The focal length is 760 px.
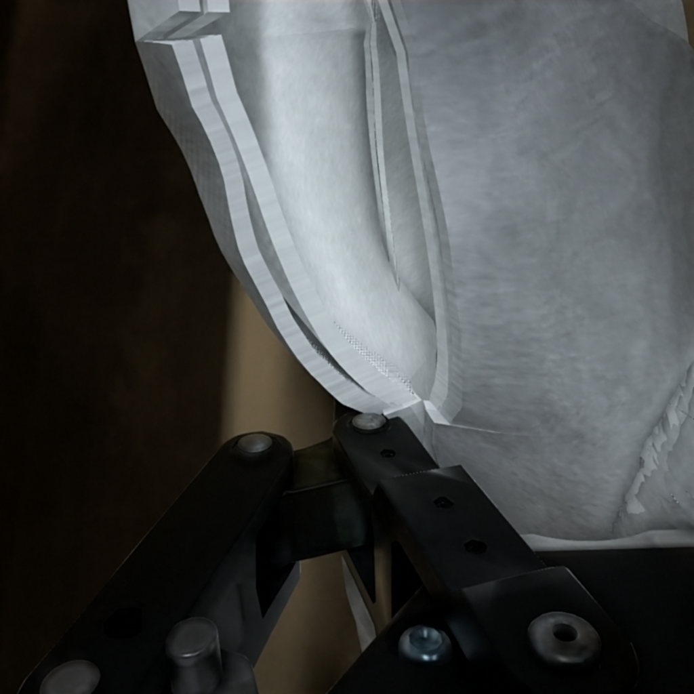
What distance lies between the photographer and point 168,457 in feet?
0.851

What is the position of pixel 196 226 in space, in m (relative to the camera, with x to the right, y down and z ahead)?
(-0.055, -0.044, 0.276)

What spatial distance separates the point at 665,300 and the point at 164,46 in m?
0.075

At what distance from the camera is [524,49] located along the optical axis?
0.287 feet

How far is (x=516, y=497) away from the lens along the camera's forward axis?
0.118 m

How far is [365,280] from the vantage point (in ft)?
0.455

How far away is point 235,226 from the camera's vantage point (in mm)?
108

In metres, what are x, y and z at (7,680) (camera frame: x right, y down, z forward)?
(-0.117, 0.115, 0.262)

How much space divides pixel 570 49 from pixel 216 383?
0.190 m

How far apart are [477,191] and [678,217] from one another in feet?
0.104

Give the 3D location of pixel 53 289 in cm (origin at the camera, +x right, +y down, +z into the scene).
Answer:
(-11.3, -2.2, 29.2)

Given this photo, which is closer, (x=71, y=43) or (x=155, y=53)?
(x=155, y=53)

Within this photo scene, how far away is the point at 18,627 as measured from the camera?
0.265 m

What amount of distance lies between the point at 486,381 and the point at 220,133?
1.97 inches

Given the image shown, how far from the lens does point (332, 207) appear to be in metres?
0.137

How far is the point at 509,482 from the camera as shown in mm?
117

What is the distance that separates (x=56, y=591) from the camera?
0.263 metres

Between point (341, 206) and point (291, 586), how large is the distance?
0.067 m

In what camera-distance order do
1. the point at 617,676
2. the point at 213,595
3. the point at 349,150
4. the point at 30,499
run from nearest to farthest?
the point at 617,676
the point at 213,595
the point at 349,150
the point at 30,499

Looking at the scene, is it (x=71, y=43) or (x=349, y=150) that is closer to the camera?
(x=349, y=150)

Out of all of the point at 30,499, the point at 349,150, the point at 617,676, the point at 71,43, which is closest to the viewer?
the point at 617,676

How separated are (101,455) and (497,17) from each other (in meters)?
0.224

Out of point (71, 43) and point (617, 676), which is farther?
point (71, 43)
